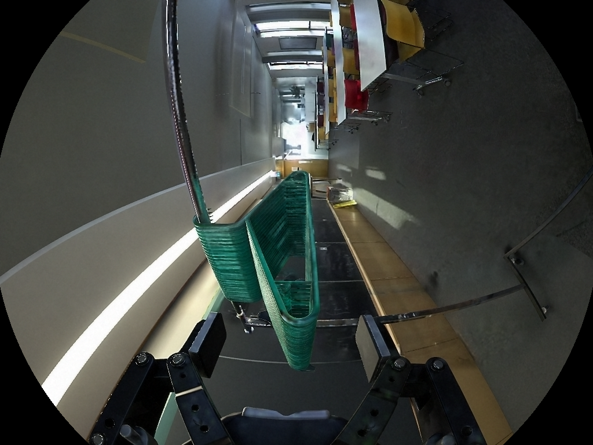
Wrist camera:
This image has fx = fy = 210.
Lateral shift needed to align the end effector with the silver clothes rail seen at x=183, y=148? A rough figure will do.
Answer:
left: 0.18 metres
up or down, end-effector frame, gripper line to the silver clothes rail seen at x=183, y=148, how far
A rough figure will do.
Answer:
up: 0.14 metres
Relative to the TCP, is the green hanger seen at x=280, y=302 off to the right? Reply YES or NO.
Answer:
NO
For the fingertips to meet pixel x=299, y=338, what sideways, vertical and forward/back shift is required? A rough figure will do.
Answer:
right: 0.01 metres, down: 0.11 metres and forward: 0.09 metres
